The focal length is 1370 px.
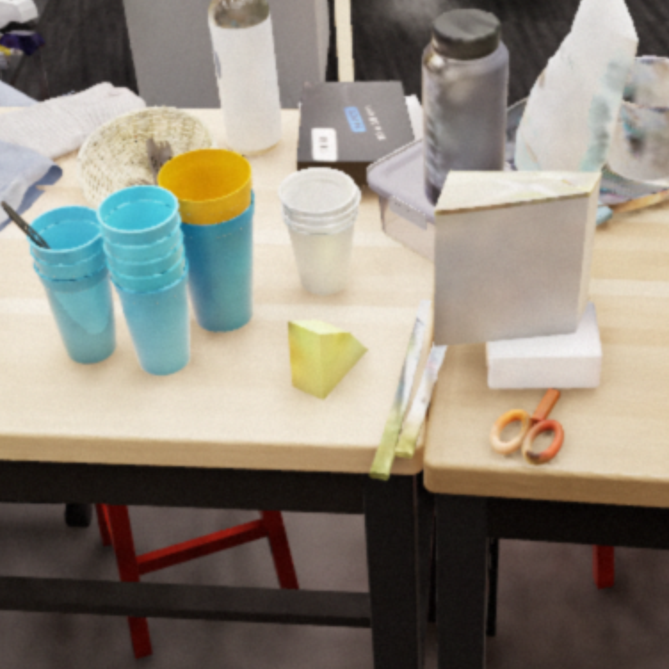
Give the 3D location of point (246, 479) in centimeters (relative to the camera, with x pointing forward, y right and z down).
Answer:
(134.7, -8.7, 14.3)

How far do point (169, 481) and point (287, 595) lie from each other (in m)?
0.666

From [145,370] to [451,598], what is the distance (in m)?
0.388

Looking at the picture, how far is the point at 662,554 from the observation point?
7.811ft

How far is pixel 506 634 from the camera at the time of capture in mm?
2276

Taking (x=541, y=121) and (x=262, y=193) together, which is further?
(x=262, y=193)

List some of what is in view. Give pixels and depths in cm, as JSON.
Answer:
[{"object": "blue cup", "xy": [128, 221], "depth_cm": 131.2}]

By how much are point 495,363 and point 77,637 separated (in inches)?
50.57

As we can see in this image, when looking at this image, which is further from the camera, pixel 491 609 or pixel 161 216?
pixel 491 609

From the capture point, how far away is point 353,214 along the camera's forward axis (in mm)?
1395

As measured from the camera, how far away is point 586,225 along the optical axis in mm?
1231

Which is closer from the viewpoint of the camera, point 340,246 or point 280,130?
point 340,246

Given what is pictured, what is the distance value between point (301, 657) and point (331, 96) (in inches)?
40.41

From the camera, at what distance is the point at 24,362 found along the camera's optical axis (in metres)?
1.399

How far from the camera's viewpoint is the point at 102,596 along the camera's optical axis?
1.994 metres

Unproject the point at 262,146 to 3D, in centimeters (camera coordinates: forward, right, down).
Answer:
(165.6, -8.7, -22.7)

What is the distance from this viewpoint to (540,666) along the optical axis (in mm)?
2223

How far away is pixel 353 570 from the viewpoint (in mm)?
2403
